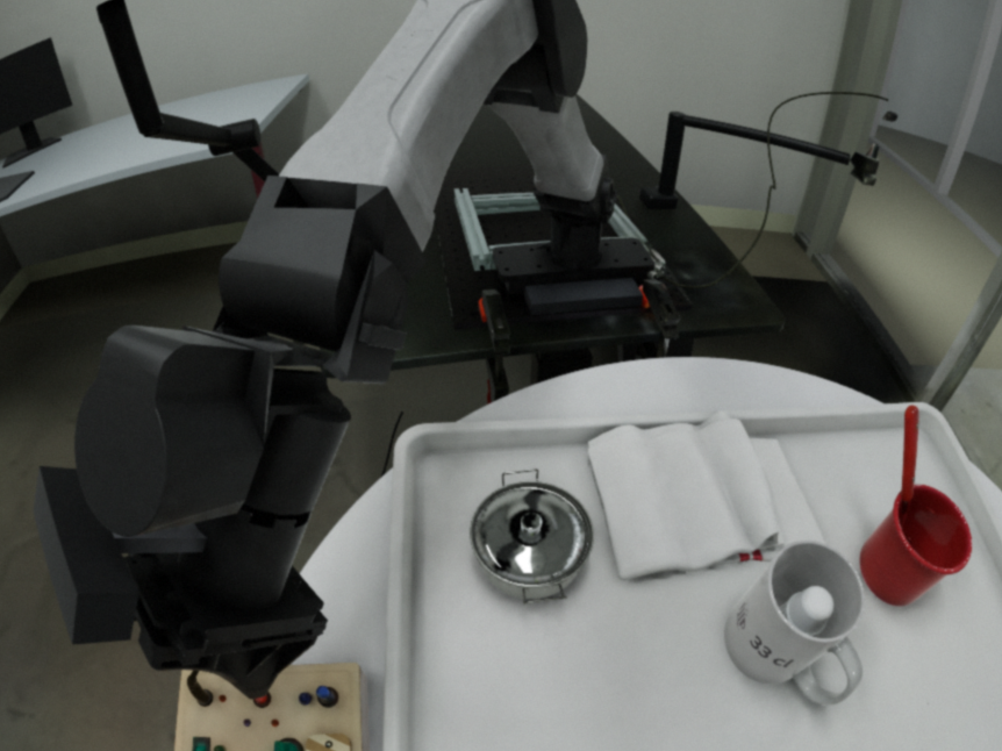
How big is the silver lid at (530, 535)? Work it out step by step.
True size ≈ 9.3 cm
Opposite edges: (473, 535), (589, 535)
Size in the image = 589 − 473 = 116 px
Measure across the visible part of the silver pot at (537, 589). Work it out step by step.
True size ≈ 10.1 cm
Opposite edges: (496, 588), (566, 490)
Size in the image = √((566 − 496)² + (588 − 490)²) = 120 px
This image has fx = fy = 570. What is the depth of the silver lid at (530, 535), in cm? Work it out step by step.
Distance from the camera = focal length × true size / size in the image = 570 × 9.3 / 116 = 45.7 cm
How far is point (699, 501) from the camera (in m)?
0.480
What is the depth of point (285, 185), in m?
0.230
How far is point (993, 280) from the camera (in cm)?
108.7
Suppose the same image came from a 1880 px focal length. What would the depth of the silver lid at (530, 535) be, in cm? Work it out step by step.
Distance from the camera = focal length × true size / size in the image = 1880 × 9.3 / 116 = 150.7 cm
